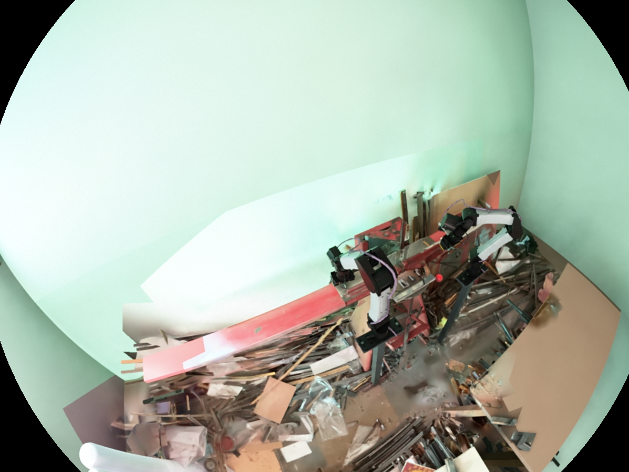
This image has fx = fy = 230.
[request] Find the depth of the clear plastic bag at column 332, row 417.
[reply] 1312 mm
[request] How much farther into the scene does the white strip at column 334, row 360 lie than the brown cardboard square at column 275, row 411?
[reply] 261 mm
[request] Are the camera and the spot at column 379, row 237 separated by more than 2000 mm? Answer yes or no.
[reply] No
